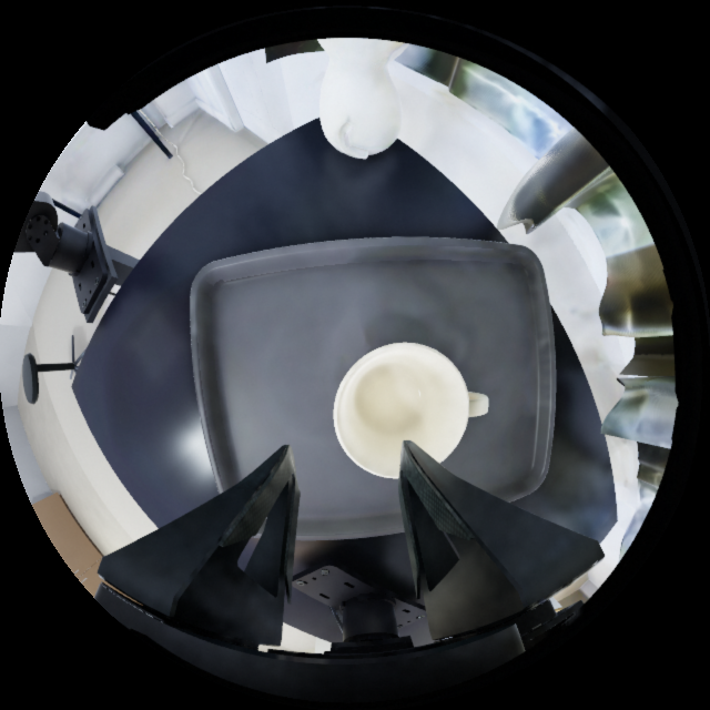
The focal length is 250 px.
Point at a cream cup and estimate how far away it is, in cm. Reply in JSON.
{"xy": [418, 391], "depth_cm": 20.6}
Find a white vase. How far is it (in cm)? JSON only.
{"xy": [366, 108], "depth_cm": 14.1}
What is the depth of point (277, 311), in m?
0.209
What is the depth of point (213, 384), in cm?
20.3
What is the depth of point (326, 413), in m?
0.212
